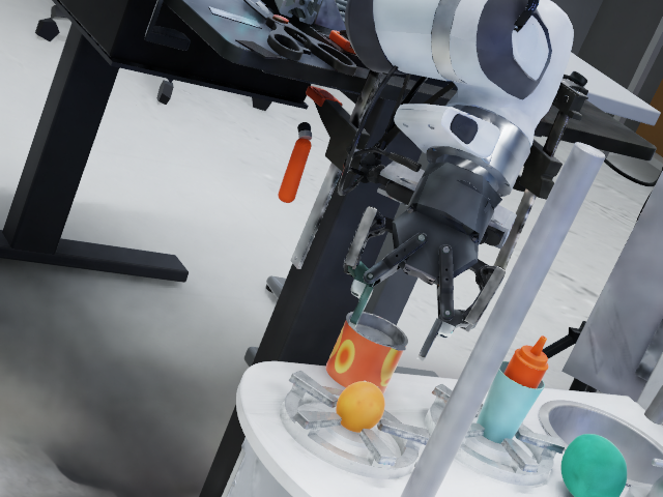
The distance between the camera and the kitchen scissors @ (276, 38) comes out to 4.8 ft.
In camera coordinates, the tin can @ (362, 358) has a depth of 4.6 ft.
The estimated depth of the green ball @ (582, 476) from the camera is 4.5 ft.
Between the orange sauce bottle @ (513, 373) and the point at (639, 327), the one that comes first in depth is the orange sauce bottle @ (513, 373).
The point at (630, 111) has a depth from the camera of 7.6 ft.
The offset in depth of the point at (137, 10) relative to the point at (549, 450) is 1.4 ft.
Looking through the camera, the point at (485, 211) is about 4.3 ft away.
